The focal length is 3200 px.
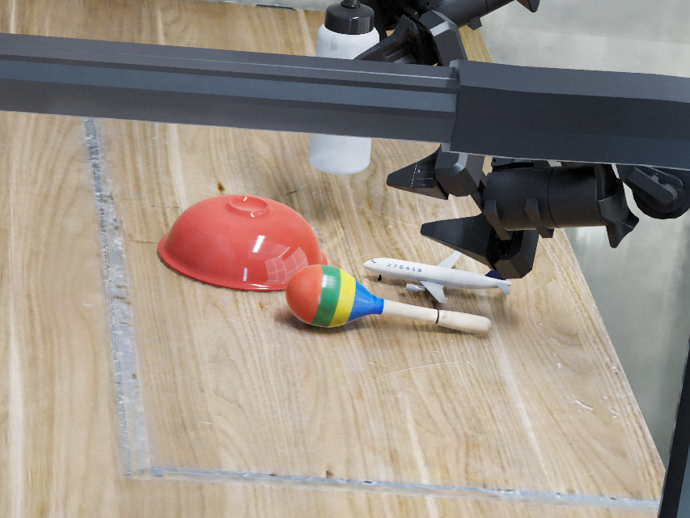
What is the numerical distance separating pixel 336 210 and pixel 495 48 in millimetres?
685

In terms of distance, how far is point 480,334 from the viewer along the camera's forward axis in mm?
3009

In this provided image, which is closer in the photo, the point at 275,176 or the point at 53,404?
the point at 53,404

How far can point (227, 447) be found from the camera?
2.722 m

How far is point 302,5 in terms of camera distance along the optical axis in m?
3.844

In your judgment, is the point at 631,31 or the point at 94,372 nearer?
the point at 94,372

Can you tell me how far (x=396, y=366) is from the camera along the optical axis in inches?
114.95

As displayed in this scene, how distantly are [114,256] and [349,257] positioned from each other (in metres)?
0.236

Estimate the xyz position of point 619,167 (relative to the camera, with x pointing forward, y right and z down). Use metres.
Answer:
(2.870, 0.246, -0.082)

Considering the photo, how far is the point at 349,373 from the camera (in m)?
2.893

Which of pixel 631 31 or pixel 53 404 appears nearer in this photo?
pixel 53 404

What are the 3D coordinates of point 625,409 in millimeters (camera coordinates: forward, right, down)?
(2892, 254, 136)

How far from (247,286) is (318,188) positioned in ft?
0.973

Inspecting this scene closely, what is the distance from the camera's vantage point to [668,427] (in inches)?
160.96

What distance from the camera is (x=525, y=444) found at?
2799 mm

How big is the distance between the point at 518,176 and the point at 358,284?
0.594 feet

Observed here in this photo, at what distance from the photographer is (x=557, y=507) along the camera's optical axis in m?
2.694
